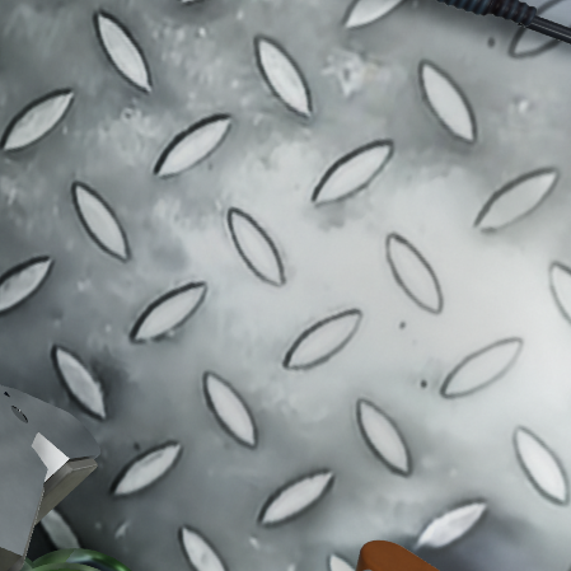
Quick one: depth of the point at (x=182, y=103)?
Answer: Approximately 195 mm.
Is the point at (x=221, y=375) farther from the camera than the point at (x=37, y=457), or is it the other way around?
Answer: The point at (x=221, y=375).
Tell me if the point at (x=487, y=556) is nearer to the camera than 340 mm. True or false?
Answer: True.
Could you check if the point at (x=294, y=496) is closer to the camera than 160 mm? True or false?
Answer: False.
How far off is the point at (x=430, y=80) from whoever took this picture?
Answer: Approximately 194 mm.
